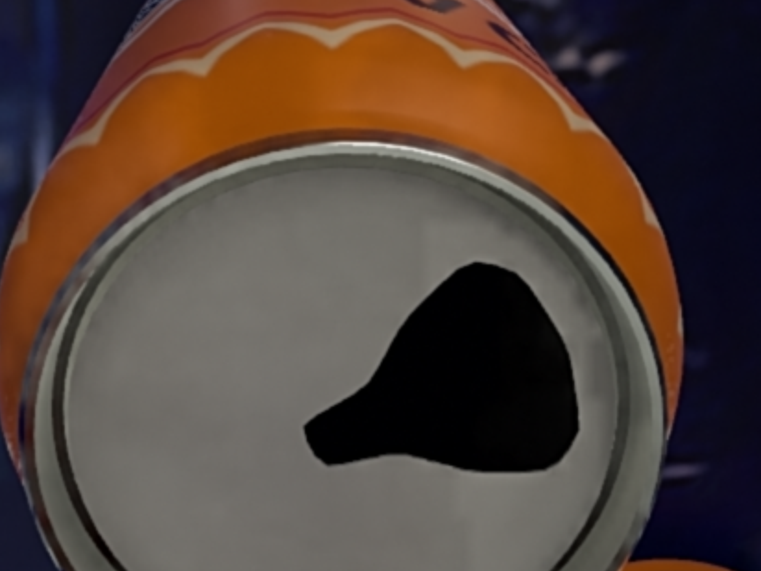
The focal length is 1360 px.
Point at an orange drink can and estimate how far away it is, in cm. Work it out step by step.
Pixel: (364, 298)
Edges: (52, 163), (649, 512)
Span in pixels = √((649 − 52)² + (512 − 163)²) = 692 px
Physical span ≈ 6.0 cm
Depth = focal length × physical span / span in pixels = 1360 × 6.0 / 692 = 11.8 cm
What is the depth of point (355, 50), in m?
0.113
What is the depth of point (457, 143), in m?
0.109
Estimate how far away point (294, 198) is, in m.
0.110
